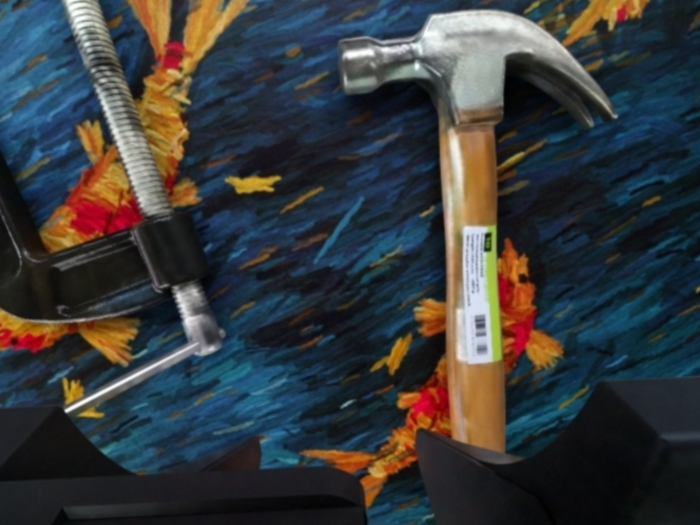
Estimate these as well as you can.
distance from camera to the hammer near (476, 47) - 0.180 m
pixel (504, 13) depth from viewpoint - 0.178 m
distance between the hammer near (476, 47) and pixel (270, 354) - 0.201 m
